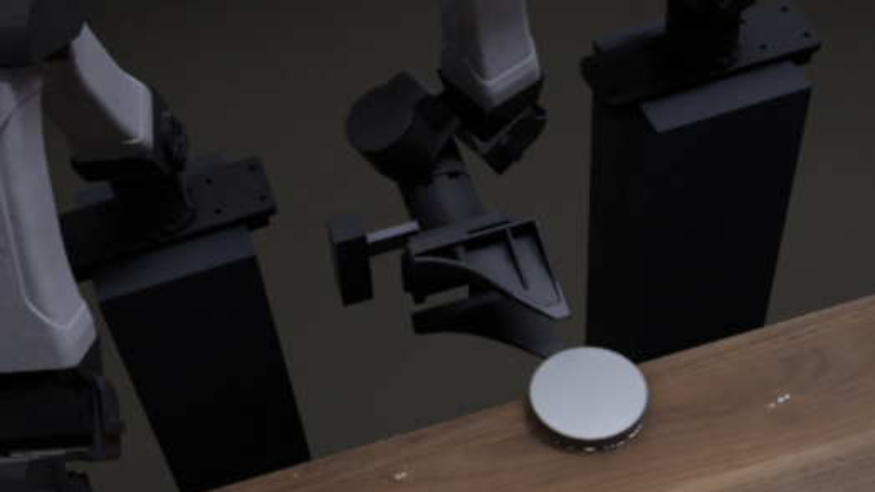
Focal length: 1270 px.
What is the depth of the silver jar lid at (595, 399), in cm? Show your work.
Real size ≈ 8.4 cm
Opposite edges: (527, 399), (648, 399)
Size in the image = 648 - 527 = 121 px
Distance = focal length × real size / size in the image = 1270 × 8.4 / 121 = 88.2 cm
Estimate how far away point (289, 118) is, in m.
2.490
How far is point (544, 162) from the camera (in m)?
2.305
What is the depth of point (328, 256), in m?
2.250
